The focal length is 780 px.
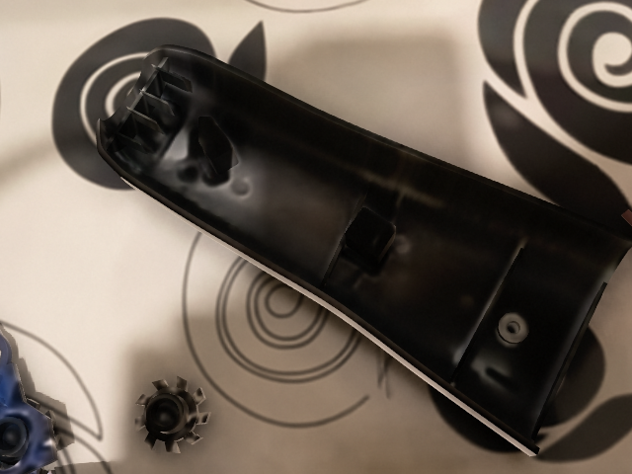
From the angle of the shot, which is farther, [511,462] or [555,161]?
[555,161]

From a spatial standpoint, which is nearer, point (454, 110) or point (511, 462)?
point (511, 462)

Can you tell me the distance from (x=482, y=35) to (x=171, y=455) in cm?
13.9

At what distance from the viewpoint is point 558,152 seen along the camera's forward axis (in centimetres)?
20.5

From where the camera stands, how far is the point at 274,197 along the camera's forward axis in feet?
0.659

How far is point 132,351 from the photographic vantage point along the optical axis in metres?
0.195

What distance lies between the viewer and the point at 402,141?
20.8cm

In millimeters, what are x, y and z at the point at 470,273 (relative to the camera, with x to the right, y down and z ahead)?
(39, 9, 194)

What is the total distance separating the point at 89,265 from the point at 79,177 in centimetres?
2.5

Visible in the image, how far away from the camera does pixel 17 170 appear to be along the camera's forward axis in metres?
0.212

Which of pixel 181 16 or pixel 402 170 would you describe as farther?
pixel 181 16

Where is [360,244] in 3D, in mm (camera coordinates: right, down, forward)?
(11, 2, 188)

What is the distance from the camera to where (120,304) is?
0.199m

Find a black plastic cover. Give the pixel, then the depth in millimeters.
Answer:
[491, 292], 192 millimeters

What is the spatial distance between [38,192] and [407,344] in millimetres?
106

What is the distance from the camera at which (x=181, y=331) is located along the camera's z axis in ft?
0.644

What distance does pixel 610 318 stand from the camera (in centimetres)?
19.1

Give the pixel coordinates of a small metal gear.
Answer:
[170, 422]

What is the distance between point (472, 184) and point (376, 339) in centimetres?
4.3
